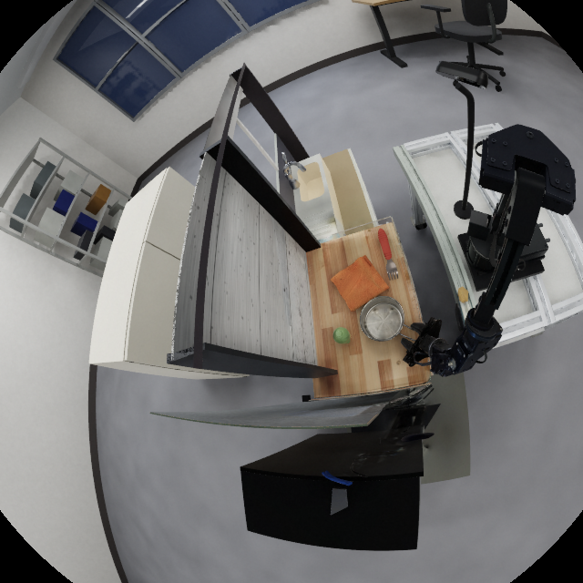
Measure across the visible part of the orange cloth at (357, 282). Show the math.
Physical size: about 10.2 cm
Opposite edges: (340, 295), (376, 270)
Size in the image = sqrt((376 - 340)^2 + (295 - 270)^2) = 44 px
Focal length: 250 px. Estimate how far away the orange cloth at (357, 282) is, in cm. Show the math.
Distance = focal length * physical size / size in the image = 250 * 10.2 / 44 = 58.0 cm
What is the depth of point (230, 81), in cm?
51.7
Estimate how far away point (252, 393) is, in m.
1.185
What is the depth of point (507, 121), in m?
0.911
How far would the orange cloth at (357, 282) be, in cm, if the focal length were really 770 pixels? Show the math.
Distance = focal length * physical size / size in the image = 770 * 10.2 / 44 = 178.5 cm
